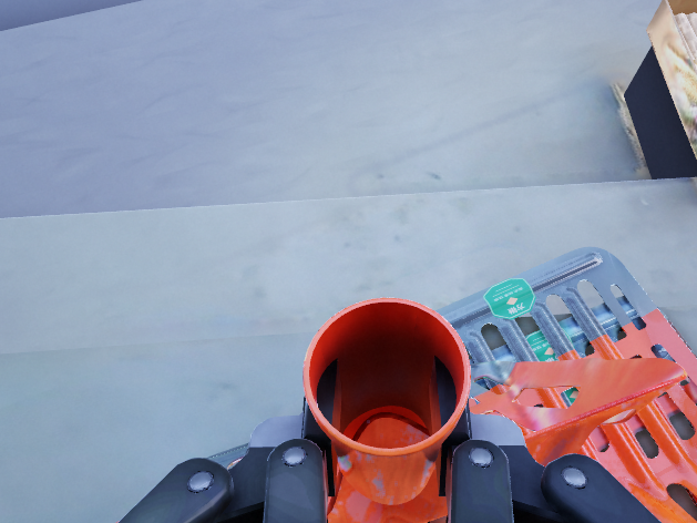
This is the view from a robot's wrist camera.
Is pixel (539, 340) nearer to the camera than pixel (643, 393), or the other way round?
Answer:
Pixel (643, 393)
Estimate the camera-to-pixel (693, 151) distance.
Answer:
About 1034mm
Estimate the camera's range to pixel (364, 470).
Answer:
About 132mm
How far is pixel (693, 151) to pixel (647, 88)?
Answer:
About 230mm
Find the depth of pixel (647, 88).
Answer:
About 1188mm
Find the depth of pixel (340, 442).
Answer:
About 115mm
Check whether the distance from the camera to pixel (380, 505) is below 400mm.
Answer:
Yes
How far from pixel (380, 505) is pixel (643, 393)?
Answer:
About 128mm
